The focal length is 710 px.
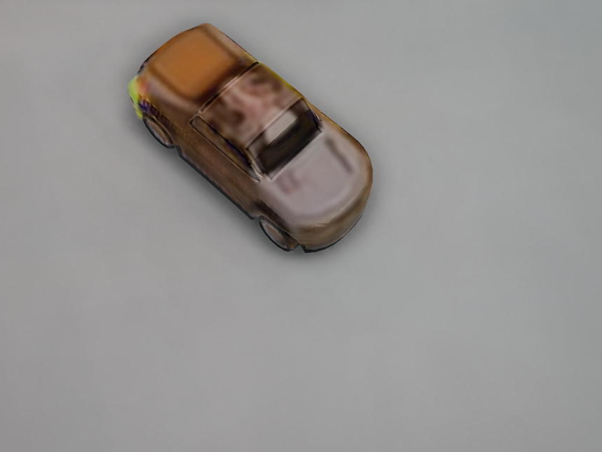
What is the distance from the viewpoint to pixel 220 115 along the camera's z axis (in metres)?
0.156

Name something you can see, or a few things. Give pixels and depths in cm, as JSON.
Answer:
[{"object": "brown toy car", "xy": [305, 195], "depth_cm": 15.7}]

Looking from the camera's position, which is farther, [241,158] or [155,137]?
[155,137]

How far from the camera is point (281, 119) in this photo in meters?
0.156

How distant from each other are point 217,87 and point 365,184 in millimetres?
42

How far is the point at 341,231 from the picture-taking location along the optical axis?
16.4cm

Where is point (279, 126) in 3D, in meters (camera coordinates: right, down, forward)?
(-0.005, -0.022, 0.156)

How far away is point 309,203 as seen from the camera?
0.515 feet

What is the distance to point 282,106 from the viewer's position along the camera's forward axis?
0.157 m

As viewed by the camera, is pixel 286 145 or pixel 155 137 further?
pixel 155 137

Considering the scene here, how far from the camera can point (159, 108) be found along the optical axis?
0.542 ft

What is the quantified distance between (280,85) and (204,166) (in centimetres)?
2.6

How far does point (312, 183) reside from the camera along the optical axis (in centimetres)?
15.8

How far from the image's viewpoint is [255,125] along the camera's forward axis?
0.155 meters

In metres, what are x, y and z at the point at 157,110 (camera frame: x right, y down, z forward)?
(-0.034, -0.027, 0.165)

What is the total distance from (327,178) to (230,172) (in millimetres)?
22
